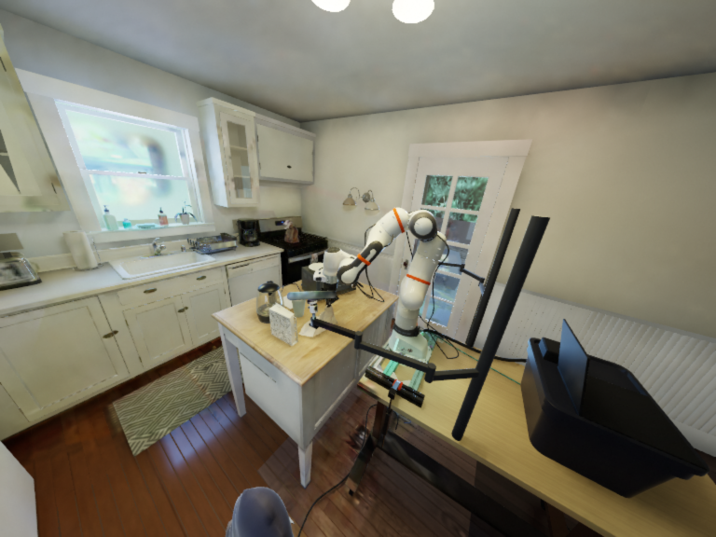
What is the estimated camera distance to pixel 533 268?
1941mm

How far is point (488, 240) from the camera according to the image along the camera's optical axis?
81.33 inches

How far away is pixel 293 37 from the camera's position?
1.260m

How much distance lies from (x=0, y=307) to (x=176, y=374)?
3.542 ft

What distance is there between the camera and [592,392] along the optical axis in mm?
711

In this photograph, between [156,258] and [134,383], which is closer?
[134,383]

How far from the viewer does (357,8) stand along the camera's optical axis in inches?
40.00

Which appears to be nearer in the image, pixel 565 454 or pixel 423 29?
pixel 565 454

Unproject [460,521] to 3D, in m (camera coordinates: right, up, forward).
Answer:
(0.571, -1.416, 1.166)

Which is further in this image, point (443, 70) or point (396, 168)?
point (396, 168)

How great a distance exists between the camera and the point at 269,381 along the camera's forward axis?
1091 millimetres

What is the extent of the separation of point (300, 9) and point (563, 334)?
1.890m

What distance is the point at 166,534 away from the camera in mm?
1038

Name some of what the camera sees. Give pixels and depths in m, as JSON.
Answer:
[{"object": "napkin holder", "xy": [283, 323], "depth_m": 1.046}, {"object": "dish rack", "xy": [227, 244], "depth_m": 2.284}, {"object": "coffee maker", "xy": [251, 223], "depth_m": 2.513}]

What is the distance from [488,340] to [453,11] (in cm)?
147.6

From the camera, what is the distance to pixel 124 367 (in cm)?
166.8

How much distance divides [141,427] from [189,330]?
0.752m

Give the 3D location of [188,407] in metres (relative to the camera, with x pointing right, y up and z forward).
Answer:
(-1.303, -1.073, 1.604)
